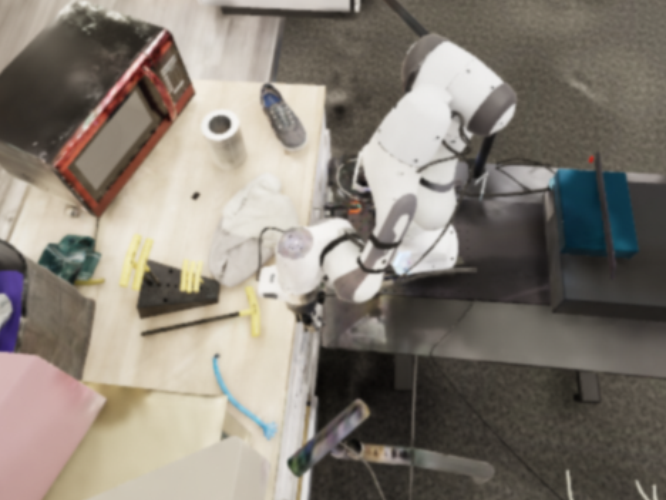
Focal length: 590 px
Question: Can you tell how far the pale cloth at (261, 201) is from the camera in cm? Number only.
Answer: 158

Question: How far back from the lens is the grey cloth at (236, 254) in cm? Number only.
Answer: 154

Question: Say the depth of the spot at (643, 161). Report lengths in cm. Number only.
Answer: 263

